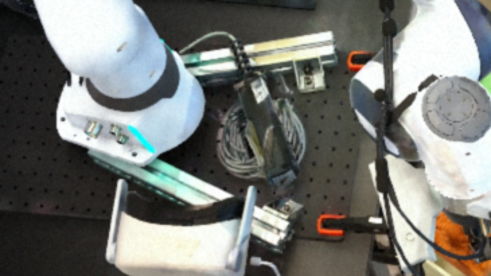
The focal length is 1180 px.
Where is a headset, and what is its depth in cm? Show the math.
Pixel: (225, 233)
Endpoints: (110, 229), (250, 236)
Size in pixels = sqrt((250 - 110)^2 + (236 - 229)^2) = 140 px
Real size ≈ 18.9 cm
Distance from the camera = focal length * real size / size in pixels = 1180 * 18.9 / 140 = 159.3 cm
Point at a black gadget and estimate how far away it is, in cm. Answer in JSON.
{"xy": [284, 167], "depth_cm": 167.2}
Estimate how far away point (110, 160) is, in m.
1.732
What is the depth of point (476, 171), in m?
1.200
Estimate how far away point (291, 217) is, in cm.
165.8
